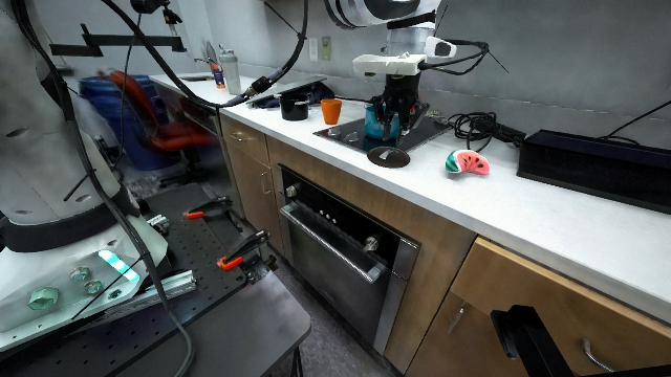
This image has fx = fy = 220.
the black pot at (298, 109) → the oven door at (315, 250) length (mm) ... 553
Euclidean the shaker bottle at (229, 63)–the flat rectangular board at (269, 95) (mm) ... 425
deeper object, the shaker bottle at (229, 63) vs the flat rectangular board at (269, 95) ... shaker bottle
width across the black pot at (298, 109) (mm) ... 104
